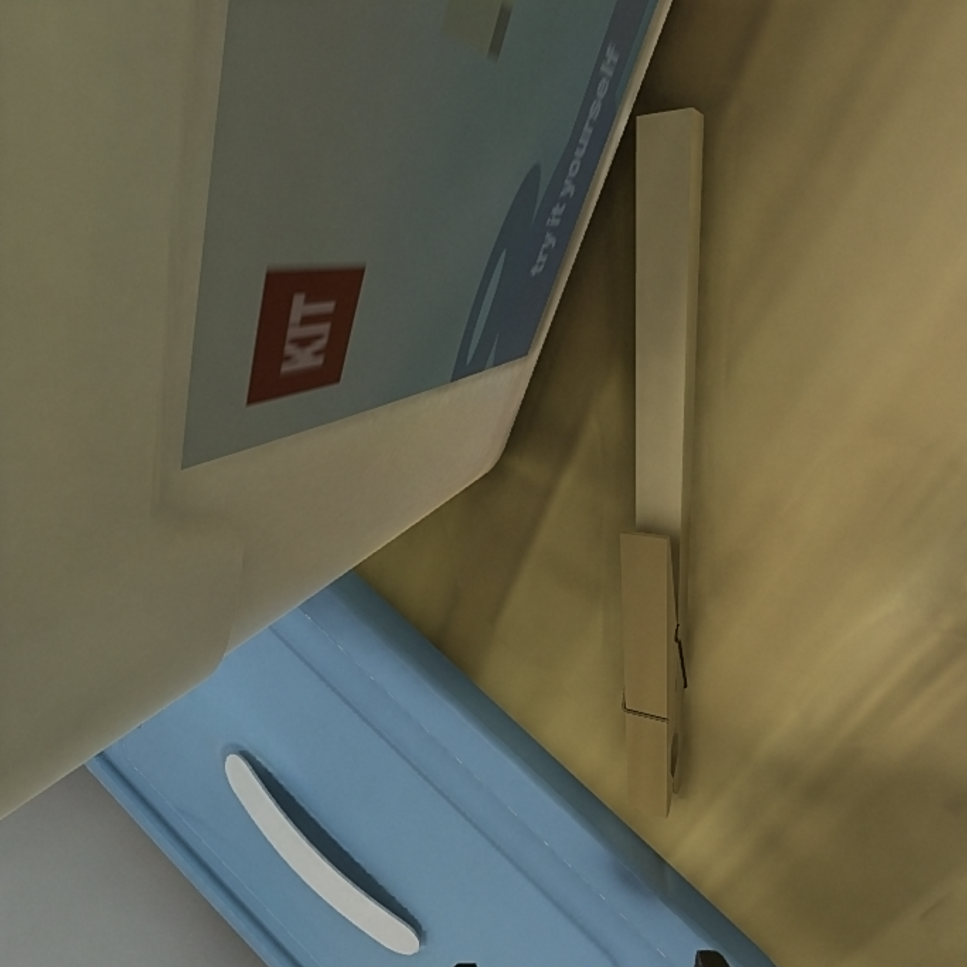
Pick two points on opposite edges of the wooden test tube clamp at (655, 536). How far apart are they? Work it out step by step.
Physical size ≈ 17.3 cm
Edges: (648, 812), (668, 112)
Size in the image = √((668 - 648)² + (812 - 112)²) = 700 px
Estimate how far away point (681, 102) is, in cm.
14.0
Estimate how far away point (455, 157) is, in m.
0.092
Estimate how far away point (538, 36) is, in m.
0.094
